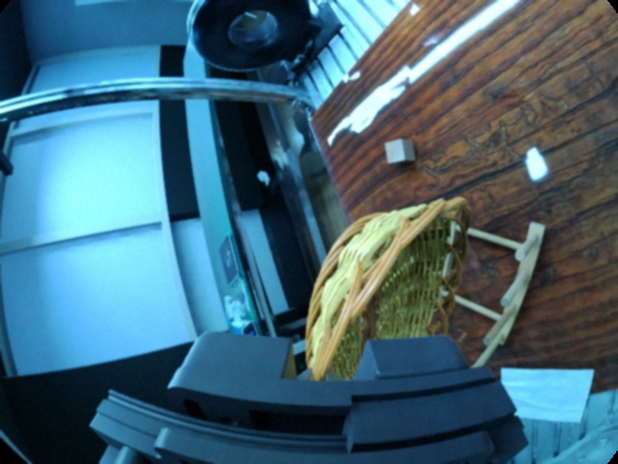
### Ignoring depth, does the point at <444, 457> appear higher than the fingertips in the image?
nope

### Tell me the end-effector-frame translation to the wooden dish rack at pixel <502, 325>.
right by 19 cm, down by 3 cm, forward by 6 cm

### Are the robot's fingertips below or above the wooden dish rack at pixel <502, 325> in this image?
below

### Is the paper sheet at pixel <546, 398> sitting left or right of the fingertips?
right

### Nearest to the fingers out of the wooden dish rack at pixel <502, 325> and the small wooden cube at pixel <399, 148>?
the wooden dish rack

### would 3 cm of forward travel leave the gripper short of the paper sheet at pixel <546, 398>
nope

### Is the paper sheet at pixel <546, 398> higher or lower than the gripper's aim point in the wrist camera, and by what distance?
down by 14 cm

